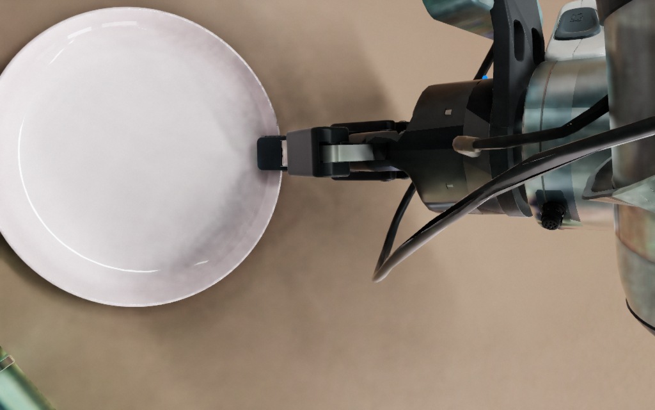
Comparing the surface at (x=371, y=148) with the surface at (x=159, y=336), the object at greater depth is the surface at (x=159, y=336).
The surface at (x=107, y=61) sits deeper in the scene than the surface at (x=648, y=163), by 20.3 cm.
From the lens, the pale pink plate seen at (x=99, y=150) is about 40.7 cm away.
